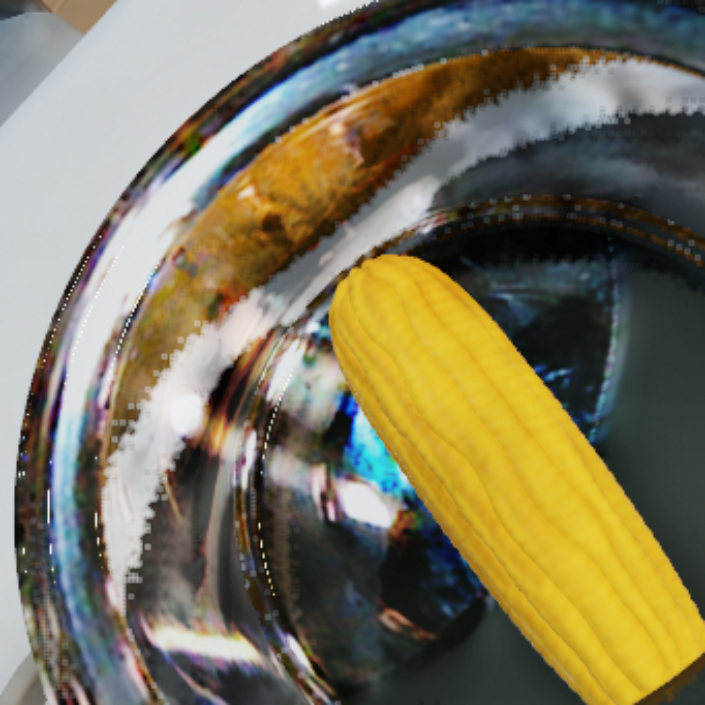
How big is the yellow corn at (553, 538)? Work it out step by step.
True size ~ 15.0 cm
Endpoints: (355, 268), (661, 684)
Apparent size = sqrt((661 - 355)**2 + (684 - 268)**2) = 516 px
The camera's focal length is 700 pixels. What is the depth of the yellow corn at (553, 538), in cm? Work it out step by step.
Distance = focal length * true size / apparent size = 700 * 15.0 / 516 = 20.3 cm
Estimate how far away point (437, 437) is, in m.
0.206
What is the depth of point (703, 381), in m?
0.238
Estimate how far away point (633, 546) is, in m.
0.189
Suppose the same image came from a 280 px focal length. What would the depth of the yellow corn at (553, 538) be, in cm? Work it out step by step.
Distance = focal length * true size / apparent size = 280 * 15.0 / 516 = 8.1 cm
